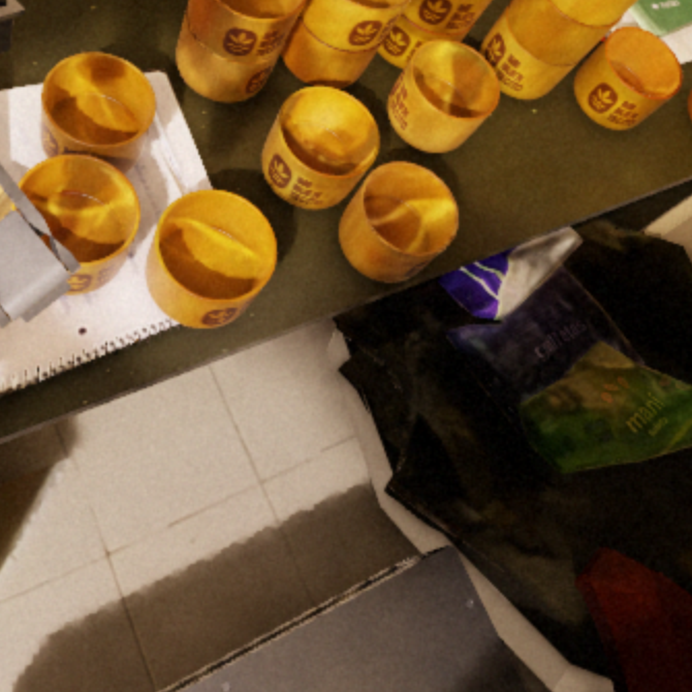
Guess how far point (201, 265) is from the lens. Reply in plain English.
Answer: Maybe 68.0cm.
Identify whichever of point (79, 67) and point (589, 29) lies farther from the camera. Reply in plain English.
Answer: Probably point (589, 29).
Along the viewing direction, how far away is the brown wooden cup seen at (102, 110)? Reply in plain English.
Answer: I'd say 69.3cm.
